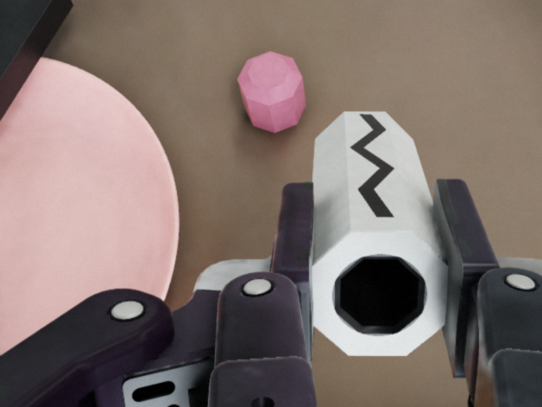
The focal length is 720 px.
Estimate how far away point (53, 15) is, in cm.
34.0
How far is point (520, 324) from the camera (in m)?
0.10
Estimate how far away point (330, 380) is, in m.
0.30
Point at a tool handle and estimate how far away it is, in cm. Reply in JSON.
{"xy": [364, 187], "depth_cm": 14.1}
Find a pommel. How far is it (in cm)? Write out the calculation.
Pixel: (260, 83)
Endpoints: (260, 55), (286, 127)
Span in the image = √((286 - 260)² + (127 - 55)²) = 77 px
Physical span ≈ 3.7 cm
Distance from the camera = focal length × physical span / span in the image = 720 × 3.7 / 77 = 34.6 cm
